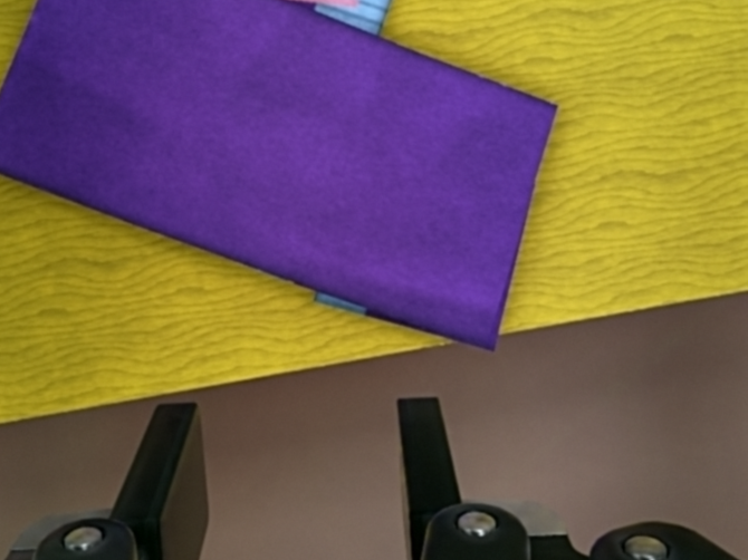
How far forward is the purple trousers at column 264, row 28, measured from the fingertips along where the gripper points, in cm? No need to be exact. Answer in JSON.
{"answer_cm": 30}
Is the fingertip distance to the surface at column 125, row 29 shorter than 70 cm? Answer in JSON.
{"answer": true}
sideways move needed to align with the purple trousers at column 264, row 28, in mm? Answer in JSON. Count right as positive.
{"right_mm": -35}
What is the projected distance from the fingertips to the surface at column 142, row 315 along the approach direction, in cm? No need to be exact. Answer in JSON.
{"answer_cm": 27}
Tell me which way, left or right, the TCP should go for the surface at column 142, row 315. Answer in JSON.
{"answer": "left"}
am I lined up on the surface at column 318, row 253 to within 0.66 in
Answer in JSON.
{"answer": false}
